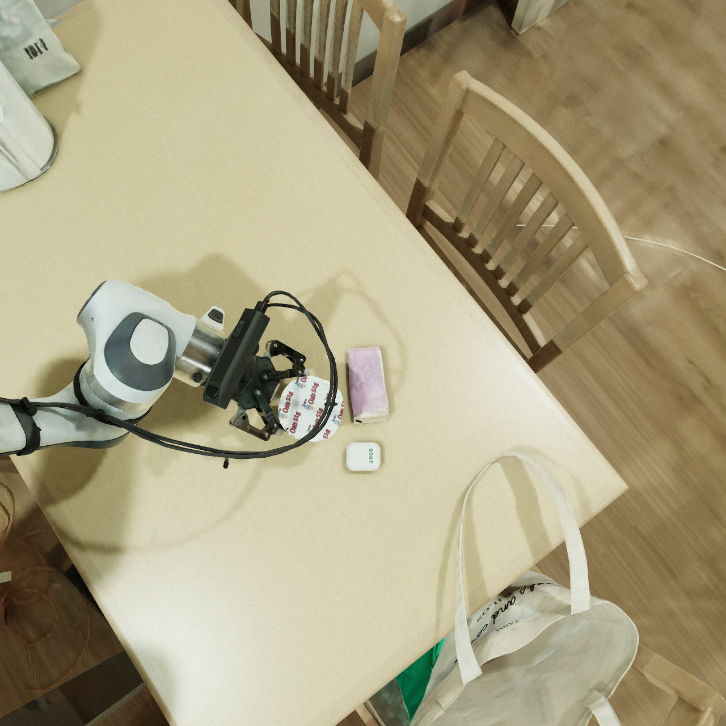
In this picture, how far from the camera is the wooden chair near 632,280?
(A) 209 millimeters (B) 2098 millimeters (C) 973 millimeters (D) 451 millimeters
C
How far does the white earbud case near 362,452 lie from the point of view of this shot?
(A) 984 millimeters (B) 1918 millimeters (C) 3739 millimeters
A
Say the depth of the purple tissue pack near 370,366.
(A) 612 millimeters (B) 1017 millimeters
B
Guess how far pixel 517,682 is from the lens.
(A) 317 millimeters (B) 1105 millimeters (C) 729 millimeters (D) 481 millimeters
B
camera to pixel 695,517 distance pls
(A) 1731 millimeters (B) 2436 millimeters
A
